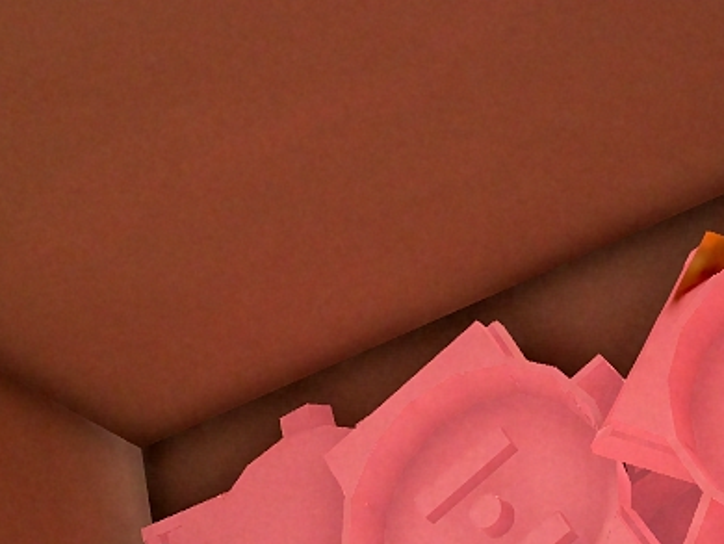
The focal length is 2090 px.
Which of these is closer to the viewer: the surface at <28, 440> or the surface at <60, 19>? -> the surface at <60, 19>
does the surface at <25, 19> exceed 100 mm in distance from the camera -> yep
Where along the depth axis is the surface at <156, 64>, counting from the camera? Measure in mm. -> about 282 mm
What depth does the camera see the surface at <47, 142> at? Measure in mm. -> about 293 mm
In this image, is the surface at <570, 34> over 480 mm away from the camera? -> nope
In this picture, how far from the camera is the surface at <17, 6>? Measure in mm. -> about 269 mm
Estimate the real-world distance between the surface at <156, 64> and the surface at <17, 6>. Measure in mm. -> about 22 mm
